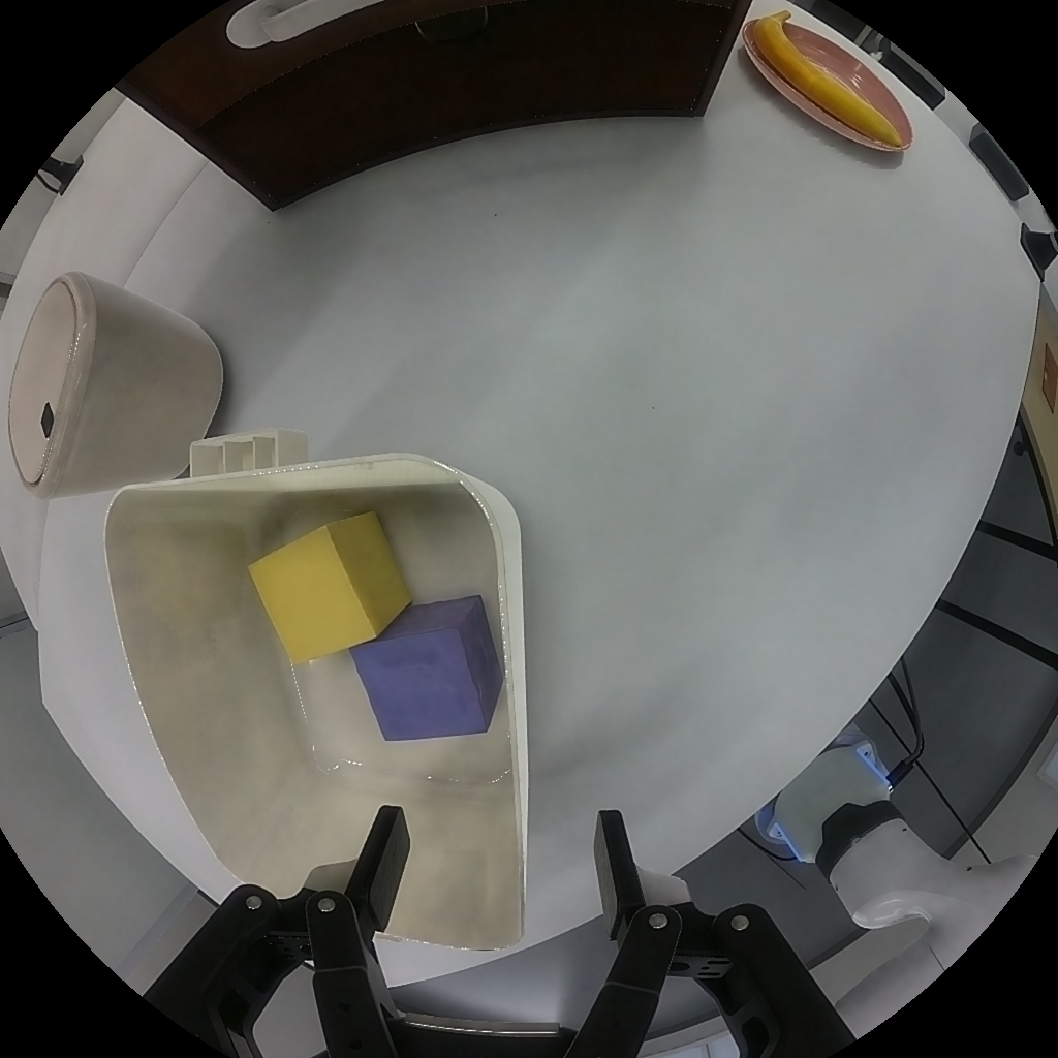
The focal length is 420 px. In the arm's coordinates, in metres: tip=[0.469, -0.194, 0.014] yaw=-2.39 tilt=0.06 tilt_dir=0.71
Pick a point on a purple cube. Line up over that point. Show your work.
Purple cube: at (456, 681)
Spot straight below the gripper: (519, 702)
Offset right in the image ≈ -0.031 m
Offset up in the image ≈ 0.009 m
Image right, in the arm's axes = (cos(yaw), sin(yaw)) = (cos(-2.39), sin(-2.39)) = (-0.731, -0.683)
Image up, in the arm's axes = (-sin(yaw), cos(yaw)) = (0.683, -0.731)
Move = offset right · image right + offset up · image up = -0.031 · (-0.731, -0.683) + 0.009 · (0.683, -0.731) = (0.029, 0.015) m
Goal = tip + move = (0.469, -0.194) + (0.029, 0.015) = (0.498, -0.179) m
Distance to move = √(0.029² + 0.015²) = 0.033 m
Lined up before moving (within 0.02 m)? 0.033 ≥ 0.02, so no
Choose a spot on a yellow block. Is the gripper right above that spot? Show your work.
Yellow block: at (310, 602)
Spot straight below the gripper: (519, 702)
Offset right in the image ≈ -0.106 m
Offset up in the image ≈ 0.046 m
Image right, in the arm's axes = (cos(yaw), sin(yaw)) = (cos(-2.39), sin(-2.39)) = (-0.731, -0.683)
Image up, in the arm's axes = (-sin(yaw), cos(yaw)) = (0.683, -0.731)
Move = offset right · image right + offset up · image up = -0.106 · (-0.731, -0.683) + 0.046 · (0.683, -0.731) = (0.109, 0.039) m
Goal = tip + move = (0.469, -0.194) + (0.109, 0.039) = (0.578, -0.155) m
Distance to move = √(0.109² + 0.039²) = 0.116 m
Lined up (within 0.02 m)? 0.116 ≥ 0.02, so no
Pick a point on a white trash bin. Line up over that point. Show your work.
White trash bin: at (103, 416)
Spot straight below the gripper: (519, 702)
Offset right in the image ≈ -0.227 m
Offset up in the image ≈ 0.151 m
Image right, in the arm's axes = (cos(yaw), sin(yaw)) = (cos(-2.39), sin(-2.39)) = (-0.731, -0.683)
Image up, in the arm's axes = (-sin(yaw), cos(yaw)) = (0.683, -0.731)
Move = offset right · image right + offset up · image up = -0.227 · (-0.731, -0.683) + 0.151 · (0.683, -0.731) = (0.269, 0.045) m
Goal = tip + move = (0.469, -0.194) + (0.269, 0.045) = (0.738, -0.149) m
Distance to move = √(0.269² + 0.045²) = 0.273 m
Lined up before moving (within 0.02 m)? 0.273 ≥ 0.02, so no
